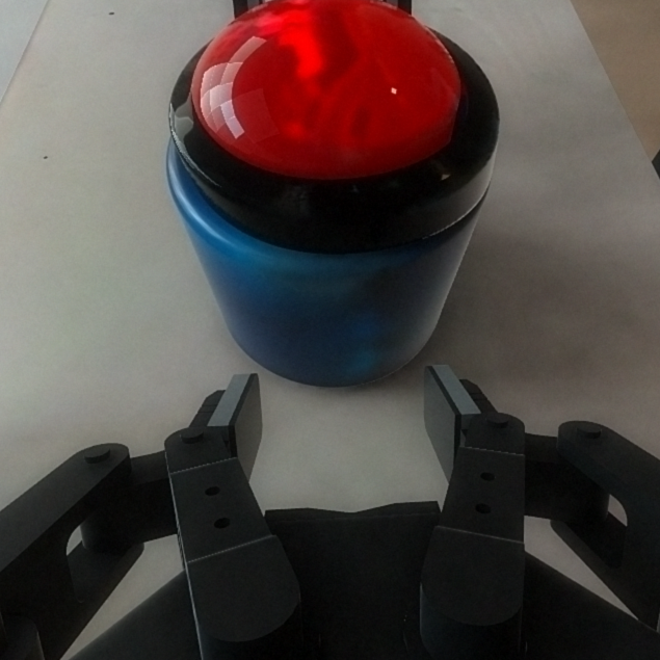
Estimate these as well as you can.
(1) Who's farther from the camera here, pixel (95, 333) or pixel (141, 520)?
Solution: pixel (95, 333)
(2) Of the button located at (348, 122) and pixel (96, 468), which has the smaller depth?
Solution: pixel (96, 468)
(3) In this picture, how far from the camera is pixel (121, 492) (m)? A rough figure will do. Number only.
Solution: 0.11
(4) Depth reading at pixel (115, 527) (m)? A rough figure will do. Number only.
Solution: 0.11
(5) Quick one: depth of pixel (456, 259) (m)? A rough figure will do. Number only.
Solution: 0.17
